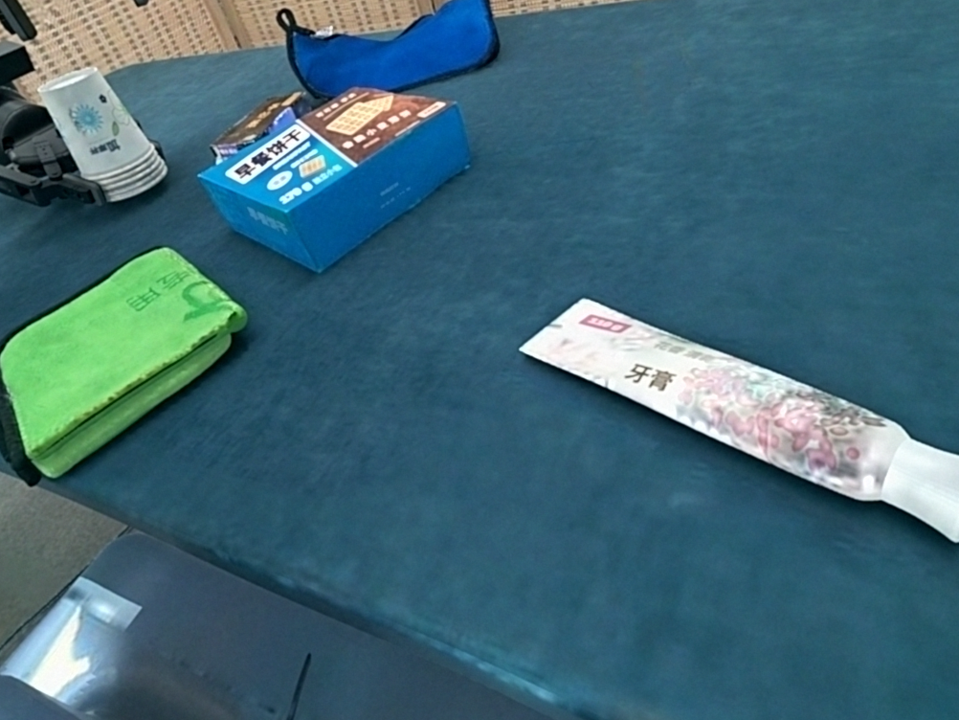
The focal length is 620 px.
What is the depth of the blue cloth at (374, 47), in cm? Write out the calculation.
Physical size ≈ 22.7 cm
Opposite edges: (287, 56), (498, 36)
Size in the image = √((498 - 287)² + (56 - 36)²) = 212 px
Distance = focal length × physical size / size in the image = 620 × 22.7 / 212 = 66.4 cm
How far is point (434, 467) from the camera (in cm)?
28.4
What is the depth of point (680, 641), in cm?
20.6
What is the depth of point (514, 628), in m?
0.222
